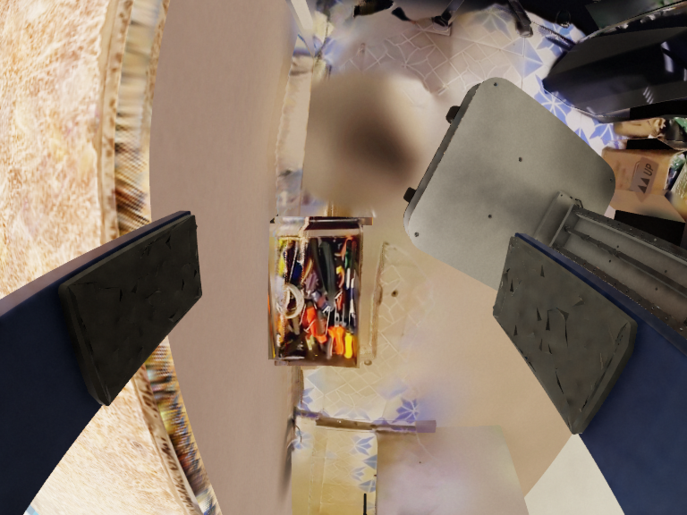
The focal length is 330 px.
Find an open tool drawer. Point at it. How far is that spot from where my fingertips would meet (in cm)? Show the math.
Where the fingertips would meet: pixel (351, 267), depth ~ 8.9 cm
Open tool drawer: pixel (301, 245), depth ~ 77.8 cm
Forward = object depth - fingertip depth = 77.8 - 8.9 = 68.9 cm
Right of the fingertips ~ -10.1 cm
Down from the fingertips ~ -3.1 cm
Total distance = sqrt(forward**2 + right**2 + down**2) = sqrt(68.9**2 + (-10.1)**2 + (-3.1)**2) = 69.7 cm
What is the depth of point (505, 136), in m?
0.736
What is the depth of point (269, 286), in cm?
80.3
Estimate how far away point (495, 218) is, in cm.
80.8
